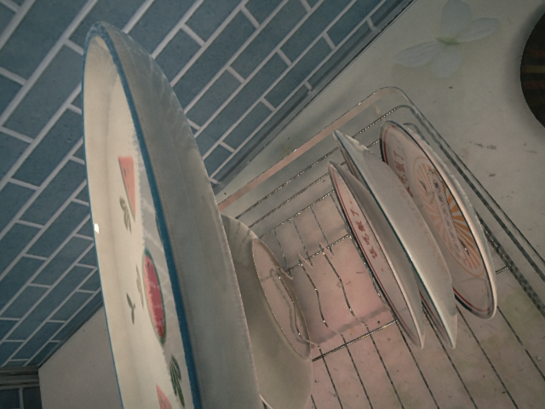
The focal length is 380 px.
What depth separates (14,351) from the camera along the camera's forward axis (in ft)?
2.33

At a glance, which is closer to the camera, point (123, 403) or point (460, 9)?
point (123, 403)

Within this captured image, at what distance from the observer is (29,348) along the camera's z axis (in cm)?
72.3

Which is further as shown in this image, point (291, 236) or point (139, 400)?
point (291, 236)

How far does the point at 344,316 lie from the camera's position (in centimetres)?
44.3

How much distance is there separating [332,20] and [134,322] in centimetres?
47.3

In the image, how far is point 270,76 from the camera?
540 mm

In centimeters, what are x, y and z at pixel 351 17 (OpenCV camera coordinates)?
(11.1, -26.4, 53.5)

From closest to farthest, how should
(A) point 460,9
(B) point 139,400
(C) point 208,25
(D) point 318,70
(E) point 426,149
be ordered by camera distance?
(B) point 139,400, (E) point 426,149, (C) point 208,25, (A) point 460,9, (D) point 318,70

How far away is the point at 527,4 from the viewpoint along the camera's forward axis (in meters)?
0.44

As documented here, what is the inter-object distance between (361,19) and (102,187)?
475mm

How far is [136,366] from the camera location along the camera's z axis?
22.0 centimetres

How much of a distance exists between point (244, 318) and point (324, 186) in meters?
0.45

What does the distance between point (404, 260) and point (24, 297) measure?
62.5 centimetres

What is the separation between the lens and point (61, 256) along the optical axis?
0.60 metres

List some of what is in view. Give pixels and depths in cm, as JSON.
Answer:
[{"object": "white plate", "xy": [168, 302], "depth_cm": 13.7}, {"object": "metal wire dish rack", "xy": [331, 129], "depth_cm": 40.2}]

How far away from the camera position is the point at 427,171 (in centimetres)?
31.8

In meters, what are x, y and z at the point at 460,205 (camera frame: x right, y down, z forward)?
(0.118, 0.001, 0.238)
